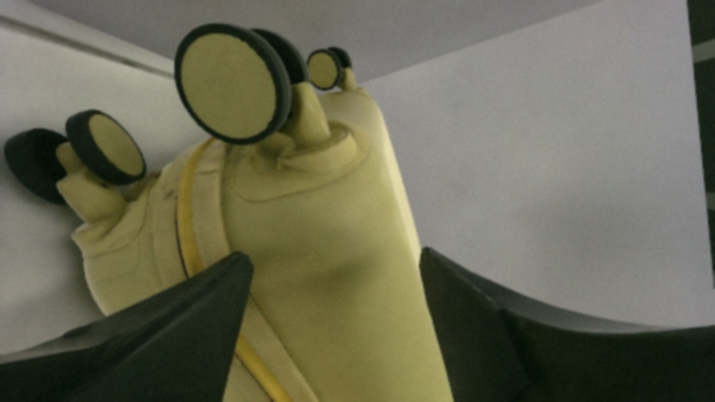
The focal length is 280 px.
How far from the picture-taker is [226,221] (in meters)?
0.150

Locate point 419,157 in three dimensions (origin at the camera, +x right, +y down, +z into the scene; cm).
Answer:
(16.8, -11.9, 74.4)

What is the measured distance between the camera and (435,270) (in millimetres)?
122

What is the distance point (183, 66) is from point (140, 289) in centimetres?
13.2

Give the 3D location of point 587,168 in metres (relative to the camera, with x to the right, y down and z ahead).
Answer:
(0.578, -0.083, 0.692)

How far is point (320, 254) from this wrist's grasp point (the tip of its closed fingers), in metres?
0.013

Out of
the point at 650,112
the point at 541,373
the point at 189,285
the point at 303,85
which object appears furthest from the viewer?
the point at 650,112

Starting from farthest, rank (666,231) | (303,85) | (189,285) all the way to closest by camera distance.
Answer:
(666,231) → (303,85) → (189,285)

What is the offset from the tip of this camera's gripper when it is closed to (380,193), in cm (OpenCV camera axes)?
(2.6, -2.6, 2.7)

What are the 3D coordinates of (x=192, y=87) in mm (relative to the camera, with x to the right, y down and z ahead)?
(-79, -55, 132)

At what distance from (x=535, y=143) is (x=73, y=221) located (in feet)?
2.762

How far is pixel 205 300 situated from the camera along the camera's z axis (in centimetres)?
9.5

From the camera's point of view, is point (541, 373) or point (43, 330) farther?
point (43, 330)

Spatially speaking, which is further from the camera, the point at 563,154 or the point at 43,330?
the point at 563,154

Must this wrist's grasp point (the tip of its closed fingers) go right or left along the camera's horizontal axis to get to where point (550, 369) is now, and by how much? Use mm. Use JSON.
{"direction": "right", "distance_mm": 53}

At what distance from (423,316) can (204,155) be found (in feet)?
0.624

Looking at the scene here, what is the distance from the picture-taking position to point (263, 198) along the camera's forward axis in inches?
5.79

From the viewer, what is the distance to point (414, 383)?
0.682ft

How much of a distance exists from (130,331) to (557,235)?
89.2 cm

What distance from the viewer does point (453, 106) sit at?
2.323 ft

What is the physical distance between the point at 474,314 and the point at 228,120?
0.137 m

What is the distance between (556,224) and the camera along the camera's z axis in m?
0.728

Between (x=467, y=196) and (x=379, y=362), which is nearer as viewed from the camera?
(x=379, y=362)

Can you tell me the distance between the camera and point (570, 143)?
686 millimetres

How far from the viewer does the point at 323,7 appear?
1.126ft

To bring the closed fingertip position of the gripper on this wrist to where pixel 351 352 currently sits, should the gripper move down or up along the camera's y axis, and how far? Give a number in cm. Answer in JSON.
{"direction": "down", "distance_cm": 7.5}

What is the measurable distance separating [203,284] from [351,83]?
369mm
